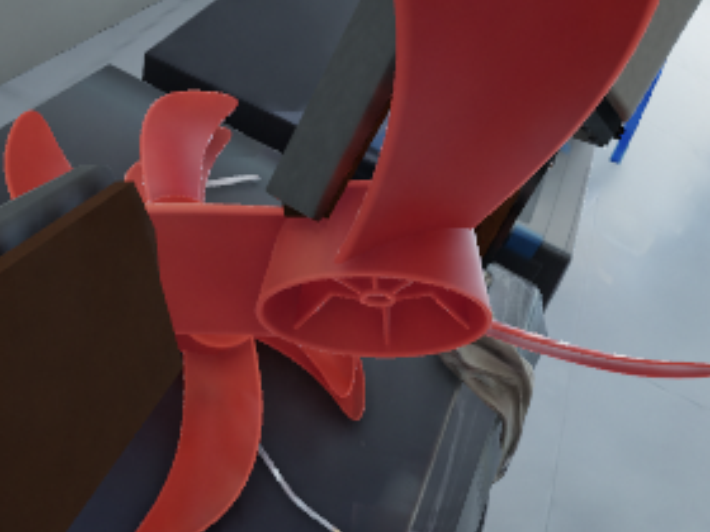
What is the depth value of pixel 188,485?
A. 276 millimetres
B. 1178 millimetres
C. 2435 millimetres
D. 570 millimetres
D
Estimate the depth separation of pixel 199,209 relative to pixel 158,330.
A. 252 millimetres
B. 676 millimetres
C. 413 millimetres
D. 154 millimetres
D
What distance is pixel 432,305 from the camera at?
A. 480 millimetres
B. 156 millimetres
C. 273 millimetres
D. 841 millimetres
C
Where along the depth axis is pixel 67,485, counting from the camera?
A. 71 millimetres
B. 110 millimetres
A
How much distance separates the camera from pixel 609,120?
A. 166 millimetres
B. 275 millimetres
B
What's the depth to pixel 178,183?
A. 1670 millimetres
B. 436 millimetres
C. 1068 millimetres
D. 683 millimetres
D
